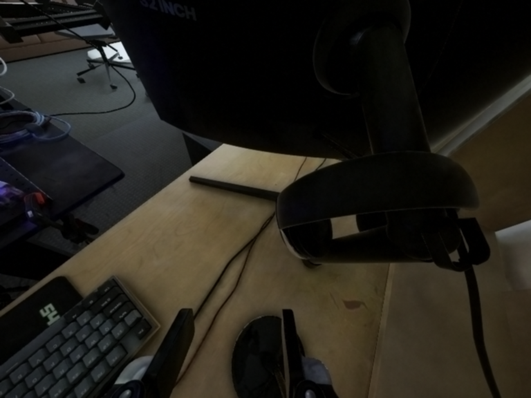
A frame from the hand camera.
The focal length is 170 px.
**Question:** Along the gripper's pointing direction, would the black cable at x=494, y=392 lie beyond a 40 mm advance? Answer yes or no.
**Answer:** no

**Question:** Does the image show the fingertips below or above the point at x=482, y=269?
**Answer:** below

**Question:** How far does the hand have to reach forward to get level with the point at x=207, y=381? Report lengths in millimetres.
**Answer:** 104 mm

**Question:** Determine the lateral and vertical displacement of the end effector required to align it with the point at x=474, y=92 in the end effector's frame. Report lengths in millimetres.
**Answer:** right: 343 mm, then up: 205 mm

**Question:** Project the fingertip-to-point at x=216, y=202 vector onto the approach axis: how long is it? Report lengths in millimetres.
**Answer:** 346 mm

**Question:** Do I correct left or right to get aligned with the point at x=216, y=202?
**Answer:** left

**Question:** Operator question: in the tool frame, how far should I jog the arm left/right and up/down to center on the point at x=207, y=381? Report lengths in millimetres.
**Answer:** left: 73 mm, then down: 233 mm

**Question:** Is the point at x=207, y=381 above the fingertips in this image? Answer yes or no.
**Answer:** no

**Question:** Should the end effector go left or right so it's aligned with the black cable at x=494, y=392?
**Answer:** right

